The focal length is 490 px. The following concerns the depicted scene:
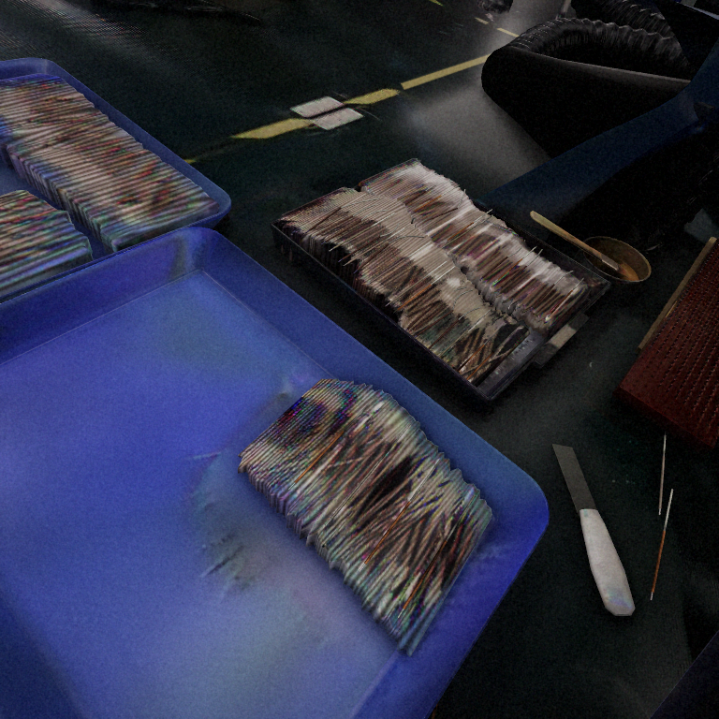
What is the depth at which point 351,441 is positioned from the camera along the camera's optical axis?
31.2cm

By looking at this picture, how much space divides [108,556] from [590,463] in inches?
12.58

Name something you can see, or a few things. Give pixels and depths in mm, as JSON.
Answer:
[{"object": "black tray", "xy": [533, 352], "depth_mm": 418}]

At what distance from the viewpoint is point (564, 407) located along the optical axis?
1.270 feet

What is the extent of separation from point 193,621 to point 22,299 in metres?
0.244

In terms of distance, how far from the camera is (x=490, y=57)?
75.2 cm

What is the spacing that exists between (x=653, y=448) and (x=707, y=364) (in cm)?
10.5

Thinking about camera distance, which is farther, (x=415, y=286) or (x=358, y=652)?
(x=415, y=286)

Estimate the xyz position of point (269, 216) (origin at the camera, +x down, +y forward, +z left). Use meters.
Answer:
(-0.143, 0.489, 0.090)

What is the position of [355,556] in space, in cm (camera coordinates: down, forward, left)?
(11.0, 27.3, 0.2)

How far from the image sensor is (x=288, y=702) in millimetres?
237

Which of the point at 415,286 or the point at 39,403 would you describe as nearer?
the point at 39,403

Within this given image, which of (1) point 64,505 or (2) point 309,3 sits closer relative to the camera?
(1) point 64,505

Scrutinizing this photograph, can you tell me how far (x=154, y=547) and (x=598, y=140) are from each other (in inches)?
19.18

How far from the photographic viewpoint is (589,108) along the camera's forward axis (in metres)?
0.536

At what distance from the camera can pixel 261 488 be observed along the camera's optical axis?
29.7 centimetres

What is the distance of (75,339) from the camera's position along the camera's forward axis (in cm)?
35.5

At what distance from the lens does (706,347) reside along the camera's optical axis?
0.432 meters
